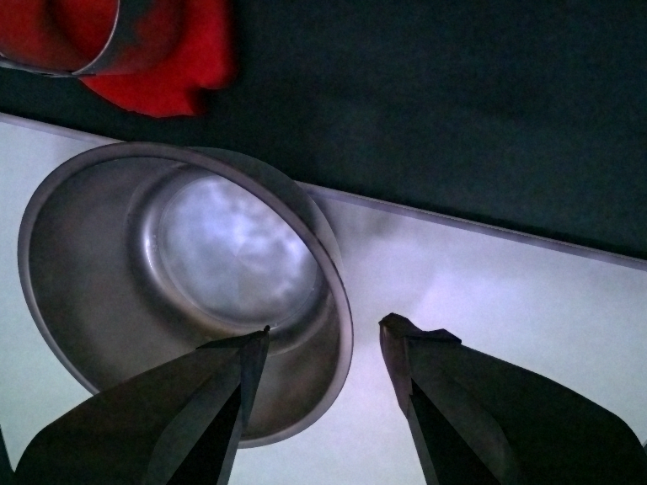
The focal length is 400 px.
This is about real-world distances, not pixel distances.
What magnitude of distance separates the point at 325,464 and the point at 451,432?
0.510 feet

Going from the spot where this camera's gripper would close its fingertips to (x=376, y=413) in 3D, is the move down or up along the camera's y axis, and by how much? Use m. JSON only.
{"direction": "down", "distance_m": 0.060}

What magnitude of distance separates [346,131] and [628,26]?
0.097 meters

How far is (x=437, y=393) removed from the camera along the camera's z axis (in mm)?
87

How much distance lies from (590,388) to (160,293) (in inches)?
7.98

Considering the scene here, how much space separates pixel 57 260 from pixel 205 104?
83 millimetres

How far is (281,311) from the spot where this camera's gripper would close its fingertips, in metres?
0.056

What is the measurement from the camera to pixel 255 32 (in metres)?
0.150

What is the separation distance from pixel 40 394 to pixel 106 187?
18.7cm

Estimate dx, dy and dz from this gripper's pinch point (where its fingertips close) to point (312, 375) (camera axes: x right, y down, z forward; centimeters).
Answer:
(-0.4, 2.5, 2.1)

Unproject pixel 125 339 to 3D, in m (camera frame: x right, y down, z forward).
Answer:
(-0.088, 0.043, 0.177)

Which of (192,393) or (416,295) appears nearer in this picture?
(192,393)

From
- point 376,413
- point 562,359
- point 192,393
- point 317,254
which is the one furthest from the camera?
point 376,413

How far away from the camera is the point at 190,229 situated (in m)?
0.180

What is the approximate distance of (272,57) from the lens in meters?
0.152

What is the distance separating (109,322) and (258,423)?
78mm

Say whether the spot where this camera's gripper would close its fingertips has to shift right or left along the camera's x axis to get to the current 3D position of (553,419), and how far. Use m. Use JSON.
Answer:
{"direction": "right", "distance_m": 0.036}

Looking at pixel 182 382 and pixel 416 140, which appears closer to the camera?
pixel 182 382

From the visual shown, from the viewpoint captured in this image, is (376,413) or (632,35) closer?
(632,35)

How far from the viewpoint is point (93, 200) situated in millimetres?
150

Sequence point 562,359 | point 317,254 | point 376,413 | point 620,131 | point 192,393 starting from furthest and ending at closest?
point 376,413, point 562,359, point 620,131, point 317,254, point 192,393

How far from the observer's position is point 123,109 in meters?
0.173

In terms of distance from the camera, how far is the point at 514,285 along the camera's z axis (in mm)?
163

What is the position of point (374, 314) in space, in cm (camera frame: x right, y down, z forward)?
(2.3, 3.3, 18.2)

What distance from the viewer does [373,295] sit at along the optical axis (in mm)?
178

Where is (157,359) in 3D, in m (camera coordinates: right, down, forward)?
(-0.076, 0.053, 0.181)

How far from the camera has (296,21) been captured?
0.146 metres
